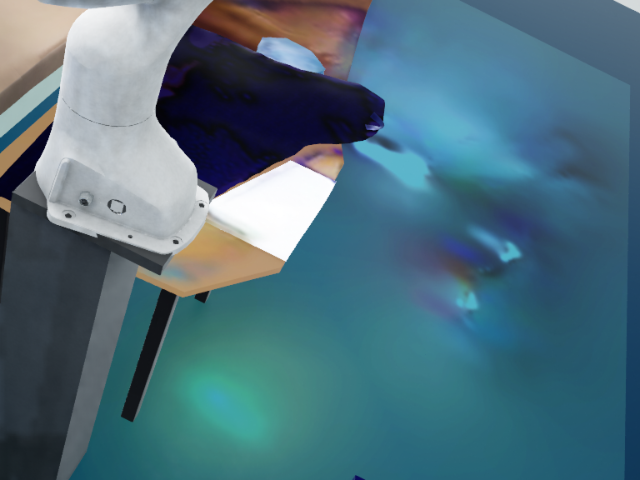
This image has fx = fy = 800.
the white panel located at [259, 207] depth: 148 centimetres.
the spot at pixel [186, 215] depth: 102 centimetres.
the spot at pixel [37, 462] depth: 141 centimetres.
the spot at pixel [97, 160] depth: 93 centimetres.
